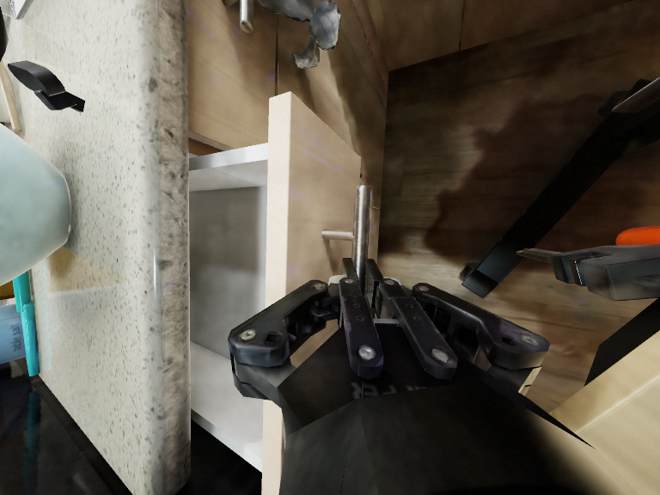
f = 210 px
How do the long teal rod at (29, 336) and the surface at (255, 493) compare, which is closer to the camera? The surface at (255, 493), it seems.
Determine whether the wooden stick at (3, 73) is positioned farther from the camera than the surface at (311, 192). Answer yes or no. Yes
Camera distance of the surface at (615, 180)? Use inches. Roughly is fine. Looks like 24 in.
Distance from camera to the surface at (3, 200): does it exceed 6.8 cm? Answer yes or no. Yes
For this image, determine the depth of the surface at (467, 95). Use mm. It's roughly 766 mm from the lens.
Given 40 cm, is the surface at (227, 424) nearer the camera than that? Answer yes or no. Yes
